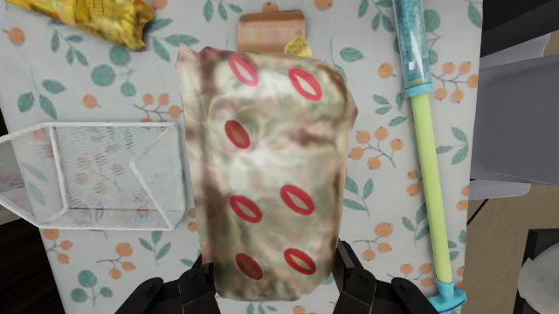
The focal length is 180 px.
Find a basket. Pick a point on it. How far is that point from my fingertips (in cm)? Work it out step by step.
Where the fingertips would meet: pixel (278, 242), depth ≈ 14.4 cm
Basket: pixel (85, 174), depth ≈ 28.5 cm
Forward = object depth - fingertip depth = 28.5 - 14.4 = 14.1 cm
Right of the fingertips ≈ -31.0 cm
Down from the fingertips ≈ -4.0 cm
Distance = √(forward² + right² + down²) = √(14.1² + (-31.0)² + (-4.0)²) = 34.3 cm
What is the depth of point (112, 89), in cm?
26.5
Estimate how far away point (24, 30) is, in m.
0.25
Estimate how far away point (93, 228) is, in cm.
25.7
